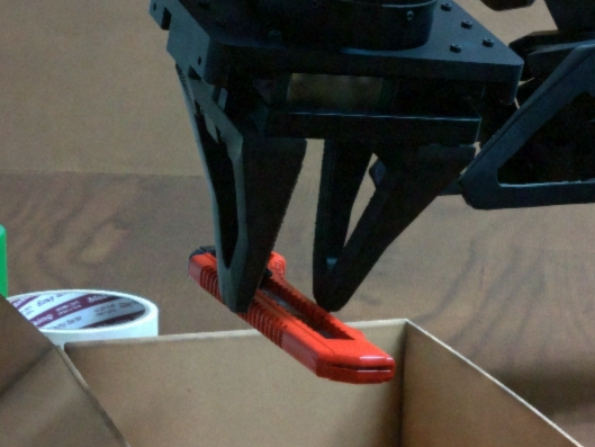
Okay, the spot at (294, 255) versus the red utility knife near (366, 363): which one's closer to the camera?
The red utility knife near (366, 363).
Looking at this photo, is the spot at (155, 140) or the spot at (312, 444) farther from where the picture was taken?
The spot at (155, 140).
the depth at the spot at (194, 8)?
Around 63.6 centimetres.
Which has the lower depth value, the spot at (42, 422) or the spot at (494, 279)?
The spot at (42, 422).
